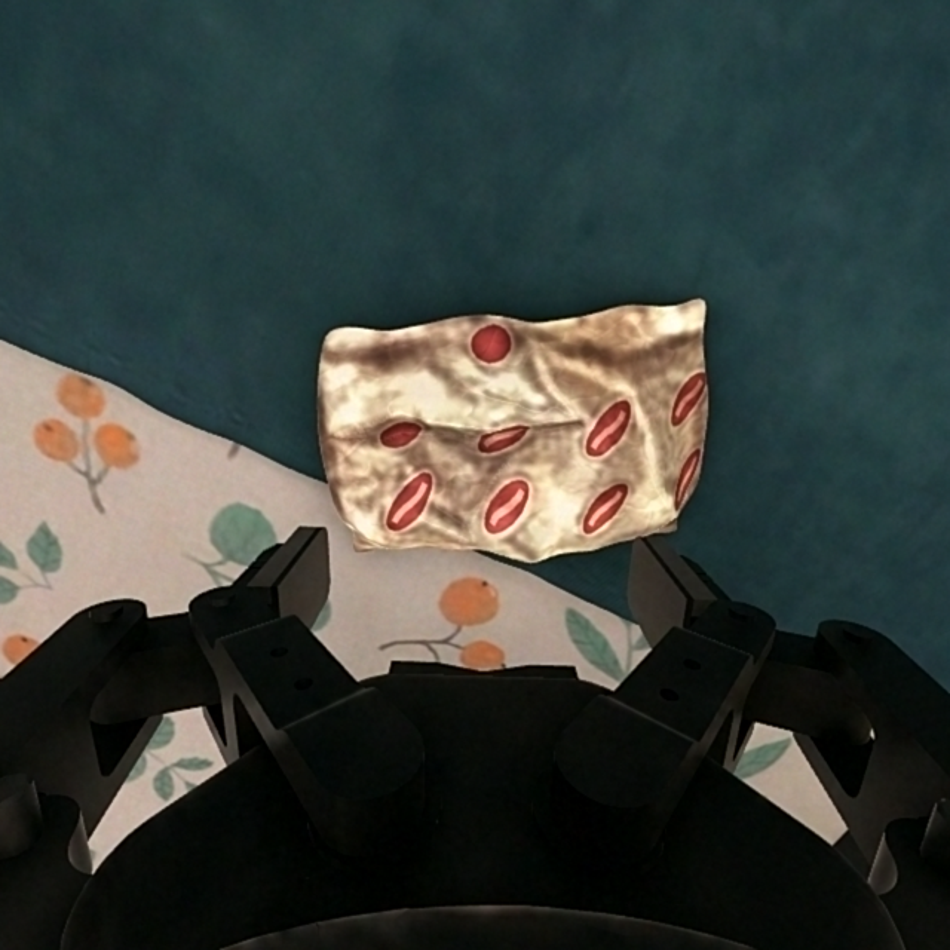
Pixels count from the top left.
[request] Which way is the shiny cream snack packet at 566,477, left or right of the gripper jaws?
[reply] right
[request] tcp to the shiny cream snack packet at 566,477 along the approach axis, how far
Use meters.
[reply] 0.051
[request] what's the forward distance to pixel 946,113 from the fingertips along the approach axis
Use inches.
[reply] 3.0
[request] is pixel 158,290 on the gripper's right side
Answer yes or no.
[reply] no
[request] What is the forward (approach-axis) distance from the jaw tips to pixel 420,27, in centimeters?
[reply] 7.9
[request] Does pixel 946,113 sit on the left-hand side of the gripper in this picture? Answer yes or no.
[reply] no
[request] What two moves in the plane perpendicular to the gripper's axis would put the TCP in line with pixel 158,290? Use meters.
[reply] 0.130 to the left / 0.078 up
